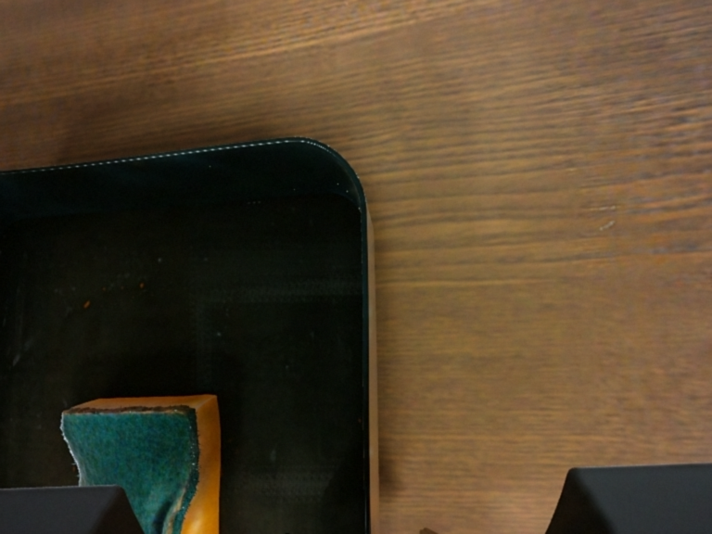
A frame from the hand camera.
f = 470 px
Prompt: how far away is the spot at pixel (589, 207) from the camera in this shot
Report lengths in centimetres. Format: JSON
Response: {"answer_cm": 15.9}

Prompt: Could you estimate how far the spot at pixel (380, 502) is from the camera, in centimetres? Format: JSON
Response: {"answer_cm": 16.8}

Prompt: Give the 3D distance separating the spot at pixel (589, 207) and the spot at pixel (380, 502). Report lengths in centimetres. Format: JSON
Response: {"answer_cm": 12.6}

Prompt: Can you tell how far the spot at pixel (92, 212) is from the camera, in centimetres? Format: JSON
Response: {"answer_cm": 19.7}

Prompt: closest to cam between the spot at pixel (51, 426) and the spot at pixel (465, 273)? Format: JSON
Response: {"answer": "spot at pixel (465, 273)"}

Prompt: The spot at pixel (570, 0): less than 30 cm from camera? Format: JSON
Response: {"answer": true}

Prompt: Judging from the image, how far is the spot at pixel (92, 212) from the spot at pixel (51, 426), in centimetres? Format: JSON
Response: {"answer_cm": 9.0}

